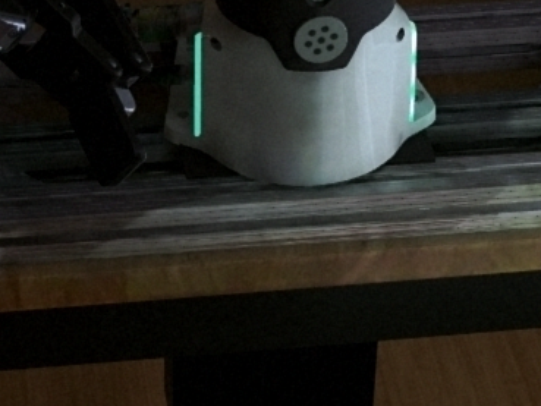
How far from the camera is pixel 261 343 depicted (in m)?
1.604

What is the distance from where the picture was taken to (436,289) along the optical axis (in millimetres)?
1599

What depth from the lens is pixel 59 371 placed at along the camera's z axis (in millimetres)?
2651

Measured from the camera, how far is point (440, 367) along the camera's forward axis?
2.671 m

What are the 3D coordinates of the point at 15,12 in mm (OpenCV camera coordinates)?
(-98, -73, 887)

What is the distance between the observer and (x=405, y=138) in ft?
5.221

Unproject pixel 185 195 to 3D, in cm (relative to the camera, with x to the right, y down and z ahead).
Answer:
(-5.7, -0.5, 154.0)

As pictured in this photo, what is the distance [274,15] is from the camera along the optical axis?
1.484 meters

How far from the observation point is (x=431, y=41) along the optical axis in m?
1.711

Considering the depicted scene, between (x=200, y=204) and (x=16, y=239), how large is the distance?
12.5cm

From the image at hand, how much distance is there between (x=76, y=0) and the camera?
36.67 inches

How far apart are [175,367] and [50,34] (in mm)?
742

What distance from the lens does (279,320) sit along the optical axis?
1.594 meters

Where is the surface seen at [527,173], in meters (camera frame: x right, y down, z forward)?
(0.172, -0.019, 1.569)
